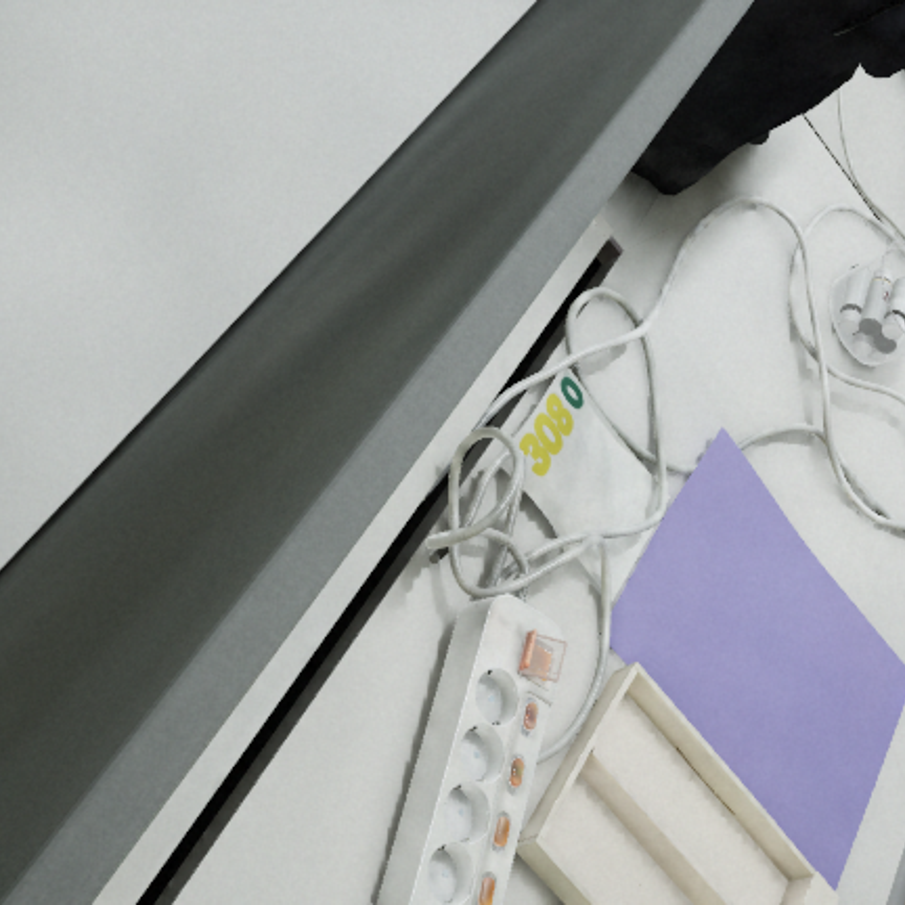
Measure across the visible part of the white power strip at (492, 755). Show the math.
Physical size ~ 8.2 cm
Edges: (423, 736), (535, 767)
Size in pixels = sqrt((535 - 423)**2 + (767 - 736)**2) = 116 px
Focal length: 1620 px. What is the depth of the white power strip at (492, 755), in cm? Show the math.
Depth = focal length * physical size / size in pixels = 1620 * 8.2 / 116 = 114.5 cm
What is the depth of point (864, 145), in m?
1.774
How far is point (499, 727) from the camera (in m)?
1.098
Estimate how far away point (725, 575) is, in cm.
138.6
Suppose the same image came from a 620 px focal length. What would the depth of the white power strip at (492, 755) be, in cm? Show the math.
Depth = focal length * physical size / size in pixels = 620 * 8.2 / 116 = 43.8 cm
